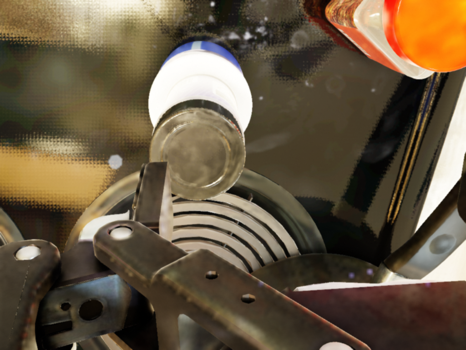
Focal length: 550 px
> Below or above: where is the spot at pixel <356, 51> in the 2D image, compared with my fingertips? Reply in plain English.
In the 2D image, the spot at pixel <356, 51> is above the fingertips.
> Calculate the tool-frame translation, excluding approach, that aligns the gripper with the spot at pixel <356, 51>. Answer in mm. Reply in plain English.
In the gripper's own frame, pointing the fingers straight at the spot at pixel <356, 51> calls for a shift of 81 millimetres to the right and 23 millimetres down.
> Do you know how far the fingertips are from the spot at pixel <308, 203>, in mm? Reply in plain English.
The gap from the gripper tips to the spot at pixel <308, 203> is around 293 millimetres.
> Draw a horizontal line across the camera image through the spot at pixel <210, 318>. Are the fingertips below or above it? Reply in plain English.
The fingertips appear above the spot at pixel <210, 318> in the camera image.
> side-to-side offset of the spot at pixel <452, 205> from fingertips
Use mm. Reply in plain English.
The lateral offset of the spot at pixel <452, 205> from the gripper fingertips is 128 millimetres to the right.
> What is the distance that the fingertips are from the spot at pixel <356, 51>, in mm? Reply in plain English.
The spot at pixel <356, 51> lies roughly 276 millimetres from the fingertips.
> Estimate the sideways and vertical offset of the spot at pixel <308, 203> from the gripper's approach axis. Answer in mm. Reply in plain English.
The sideways and vertical offset from the gripper's axis to the spot at pixel <308, 203> is 49 millimetres to the right and 148 millimetres down.
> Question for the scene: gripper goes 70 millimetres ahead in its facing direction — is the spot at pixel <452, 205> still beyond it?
yep
